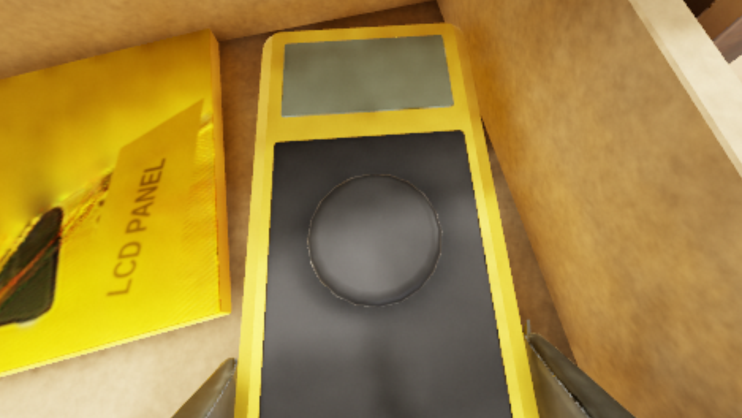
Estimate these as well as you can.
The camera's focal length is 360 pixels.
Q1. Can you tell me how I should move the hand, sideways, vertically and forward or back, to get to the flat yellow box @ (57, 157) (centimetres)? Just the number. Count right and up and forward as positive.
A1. -11.6, +3.3, +6.4

